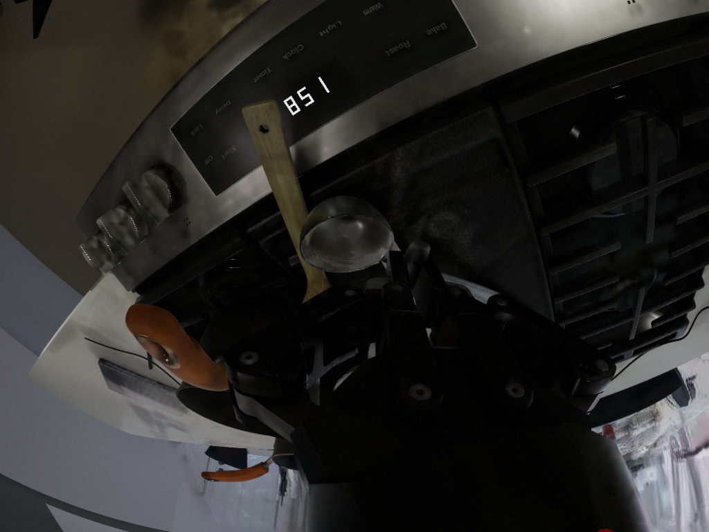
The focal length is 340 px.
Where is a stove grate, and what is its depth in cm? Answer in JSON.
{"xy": [611, 73], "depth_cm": 15.6}
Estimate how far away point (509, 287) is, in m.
0.329
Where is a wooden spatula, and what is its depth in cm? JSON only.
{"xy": [273, 154], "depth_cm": 22.5}
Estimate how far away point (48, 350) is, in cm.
72.6
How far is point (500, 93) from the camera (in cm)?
20.7
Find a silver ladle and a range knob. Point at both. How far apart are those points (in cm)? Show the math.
Silver ladle: at (340, 247), depth ≈ 28.0 cm
Range knob: at (117, 222), depth ≈ 30.8 cm
Difference across the image ≈ 25.4 cm
Depth difference = 30.8 - 28.0 = 2.8 cm
Straight-line distance = √(difference across the image² + depth difference²) = √(25.4² + 2.8²) = 25.6 cm
